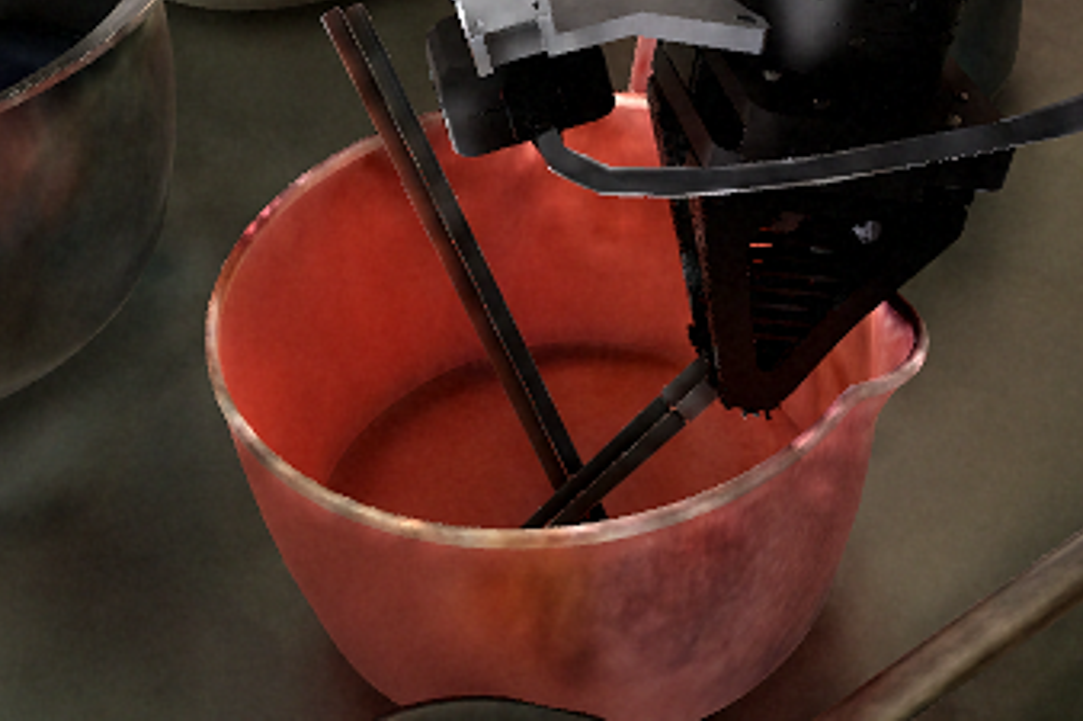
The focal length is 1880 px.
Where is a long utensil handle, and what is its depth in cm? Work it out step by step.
Pixel: (966, 645)
Endpoints: (1039, 557), (1076, 610)
Size in the image = √((1076 − 1039)² + (610 − 557)²) = 65 px
Real size ≈ 1.7 cm
Distance from the camera = focal length × real size / size in the image = 1880 × 1.7 / 65 = 49.2 cm
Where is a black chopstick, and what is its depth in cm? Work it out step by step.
Pixel: (485, 328)
Endpoints: (330, 11), (563, 486)
Size in the image = √((563 − 330)² + (486 − 11)²) = 529 px
Real size ≈ 16.0 cm
Distance from the camera = focal length × real size / size in the image = 1880 × 16.0 / 529 = 56.9 cm
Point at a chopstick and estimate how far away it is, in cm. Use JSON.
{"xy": [616, 453], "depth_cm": 51.7}
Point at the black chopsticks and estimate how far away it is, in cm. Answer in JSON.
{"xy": [565, 450], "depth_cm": 53.1}
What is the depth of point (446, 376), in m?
0.614
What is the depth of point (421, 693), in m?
0.498
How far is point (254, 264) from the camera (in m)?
0.541
